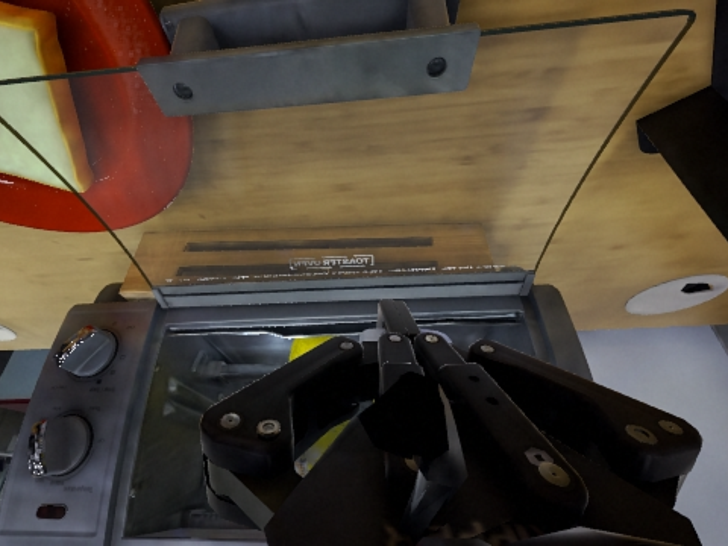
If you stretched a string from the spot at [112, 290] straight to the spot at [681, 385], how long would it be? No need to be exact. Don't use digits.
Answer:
Seventy centimetres.
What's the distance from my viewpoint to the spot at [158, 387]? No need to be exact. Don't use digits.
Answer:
Twenty-four centimetres.
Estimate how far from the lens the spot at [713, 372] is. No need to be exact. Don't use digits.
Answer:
Fifty-two centimetres.
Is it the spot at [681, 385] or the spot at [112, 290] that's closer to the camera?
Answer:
The spot at [112, 290].
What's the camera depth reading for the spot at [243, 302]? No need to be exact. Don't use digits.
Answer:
Twenty-six centimetres.
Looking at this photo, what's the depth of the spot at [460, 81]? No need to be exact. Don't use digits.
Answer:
Fourteen centimetres.
